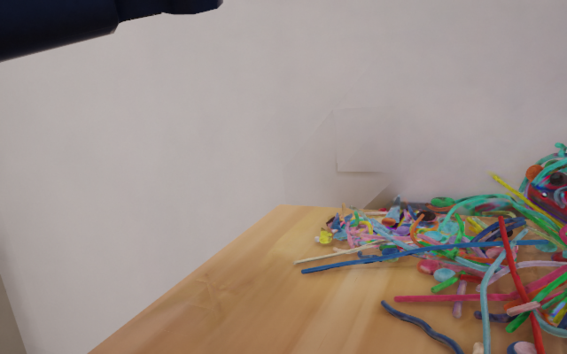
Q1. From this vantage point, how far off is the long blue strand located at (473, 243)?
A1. roughly 19.4 inches

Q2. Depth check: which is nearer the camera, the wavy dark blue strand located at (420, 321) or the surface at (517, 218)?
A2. the wavy dark blue strand located at (420, 321)

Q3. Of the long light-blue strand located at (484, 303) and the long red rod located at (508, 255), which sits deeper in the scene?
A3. the long red rod

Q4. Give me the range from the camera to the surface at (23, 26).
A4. roughly 11.8 inches

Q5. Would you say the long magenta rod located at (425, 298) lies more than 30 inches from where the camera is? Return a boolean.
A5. false

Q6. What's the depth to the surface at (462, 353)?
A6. roughly 13.8 inches

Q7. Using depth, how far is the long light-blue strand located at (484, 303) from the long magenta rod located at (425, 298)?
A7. roughly 2.5 inches

